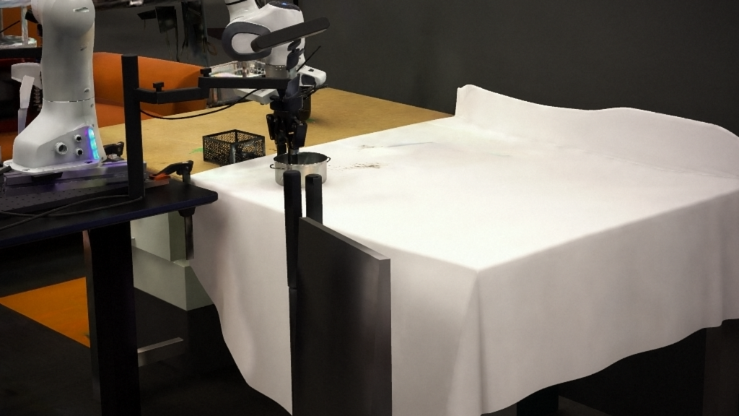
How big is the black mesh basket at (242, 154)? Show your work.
Real size ≈ 15.1 cm
Edges: (202, 153), (264, 140)
Size in the image = sqrt((264 - 202)^2 + (153 - 140)^2) = 63 px
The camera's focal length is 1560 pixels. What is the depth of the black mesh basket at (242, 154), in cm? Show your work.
Depth = focal length * real size / size in the image = 1560 * 15.1 / 63 = 373.9 cm
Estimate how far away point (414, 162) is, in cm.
360.5
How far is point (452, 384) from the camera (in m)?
2.821
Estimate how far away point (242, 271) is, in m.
3.334
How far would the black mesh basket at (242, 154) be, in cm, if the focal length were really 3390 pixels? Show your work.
Depth = focal length * real size / size in the image = 3390 * 15.1 / 63 = 812.5 cm
